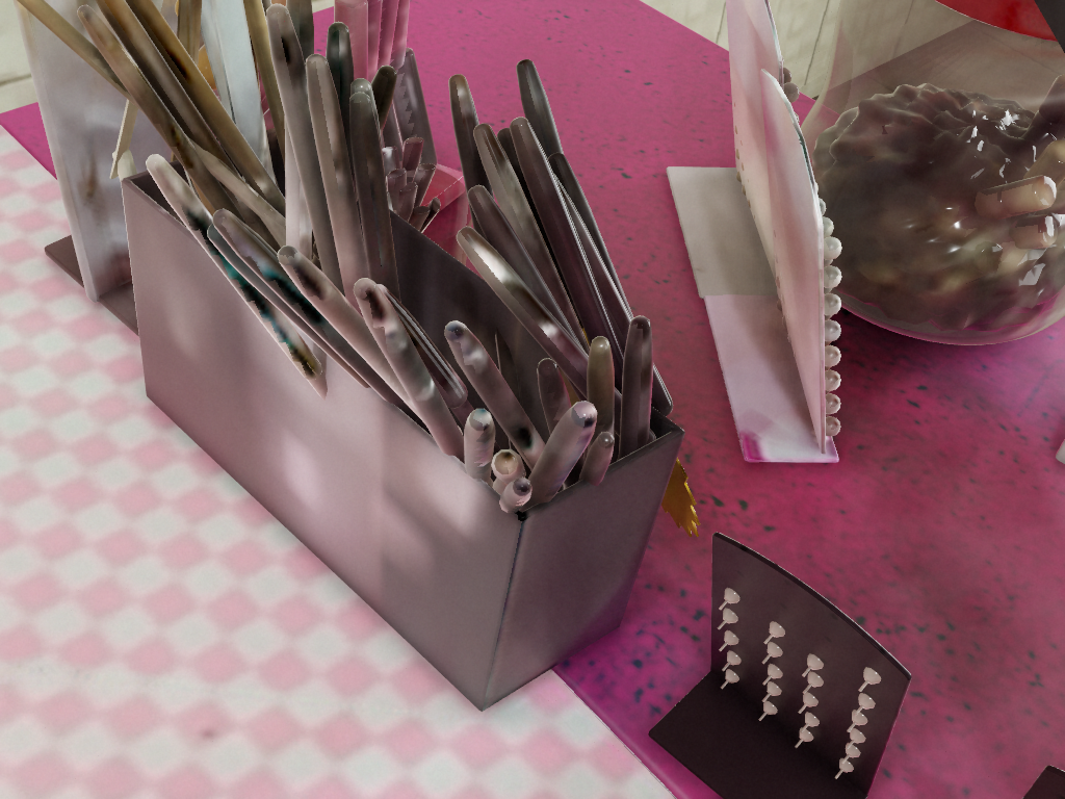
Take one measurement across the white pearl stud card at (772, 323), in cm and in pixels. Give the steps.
True size ~ 14.1 cm
Opposite edges: (772, 76), (772, 462)
Size in the image = 462 - 76 = 386 px
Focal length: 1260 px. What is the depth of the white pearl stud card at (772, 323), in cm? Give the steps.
Depth = focal length * true size / size in the image = 1260 * 14.1 / 386 = 46.0 cm
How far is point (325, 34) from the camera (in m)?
0.66
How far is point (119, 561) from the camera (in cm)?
41.9
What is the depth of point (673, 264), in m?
0.55
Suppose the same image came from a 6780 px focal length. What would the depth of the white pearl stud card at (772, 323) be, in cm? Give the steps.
Depth = focal length * true size / size in the image = 6780 * 14.1 / 386 = 247.7 cm
